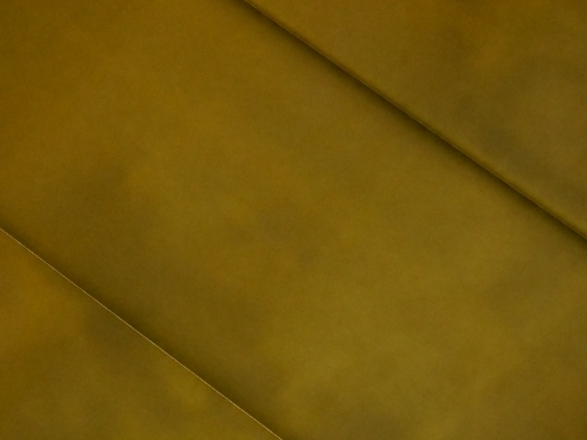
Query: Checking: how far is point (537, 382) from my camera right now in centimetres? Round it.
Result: Around 83 cm
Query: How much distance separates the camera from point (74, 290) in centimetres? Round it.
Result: Around 84 cm
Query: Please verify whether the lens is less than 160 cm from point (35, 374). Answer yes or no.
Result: Yes
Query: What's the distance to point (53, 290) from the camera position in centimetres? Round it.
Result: Around 84 cm
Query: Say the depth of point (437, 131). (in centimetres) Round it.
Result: Around 86 cm
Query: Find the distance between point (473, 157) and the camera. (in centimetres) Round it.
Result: Around 86 cm
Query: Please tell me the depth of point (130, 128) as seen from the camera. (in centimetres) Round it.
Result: Around 87 cm
